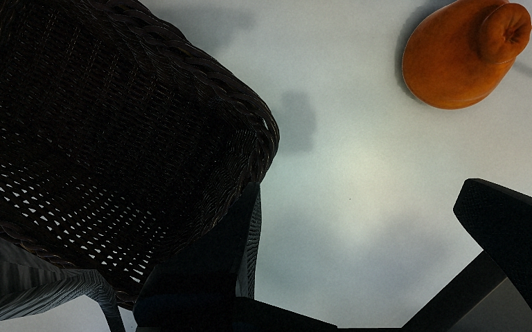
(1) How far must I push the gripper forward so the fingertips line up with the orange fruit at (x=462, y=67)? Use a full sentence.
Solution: To be level with the orange fruit at (x=462, y=67), the gripper must still advance 4.3 inches.
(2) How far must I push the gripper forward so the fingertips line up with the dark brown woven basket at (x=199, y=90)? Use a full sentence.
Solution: To be level with the dark brown woven basket at (x=199, y=90), the gripper must still advance 3.8 inches.
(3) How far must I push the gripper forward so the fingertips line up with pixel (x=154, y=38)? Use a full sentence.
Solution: To be level with pixel (x=154, y=38), the gripper must still advance 2.7 inches.
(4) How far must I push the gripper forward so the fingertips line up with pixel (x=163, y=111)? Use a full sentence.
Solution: To be level with pixel (x=163, y=111), the gripper must still advance 5.0 inches.
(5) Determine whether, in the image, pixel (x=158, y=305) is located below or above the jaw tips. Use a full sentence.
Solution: Pixel (x=158, y=305) appears below the jaw tips in the image.
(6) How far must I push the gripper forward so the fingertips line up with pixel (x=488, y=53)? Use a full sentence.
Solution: To be level with pixel (x=488, y=53), the gripper must still advance 3.8 inches.
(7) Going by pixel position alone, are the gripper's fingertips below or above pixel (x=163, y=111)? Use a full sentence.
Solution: In the picture, the gripper's fingertips are below pixel (x=163, y=111).
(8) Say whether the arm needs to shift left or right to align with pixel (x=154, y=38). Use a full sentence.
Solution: To center on pixel (x=154, y=38), the arm must translate left.
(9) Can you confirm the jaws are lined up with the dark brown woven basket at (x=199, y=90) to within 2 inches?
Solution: no
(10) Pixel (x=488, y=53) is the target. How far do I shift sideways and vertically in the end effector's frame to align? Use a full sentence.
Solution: The sideways and vertical offset from the gripper's axis to pixel (x=488, y=53) is 4.5 inches right and 2.3 inches up.
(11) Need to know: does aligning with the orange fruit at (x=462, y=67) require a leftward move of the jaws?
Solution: no
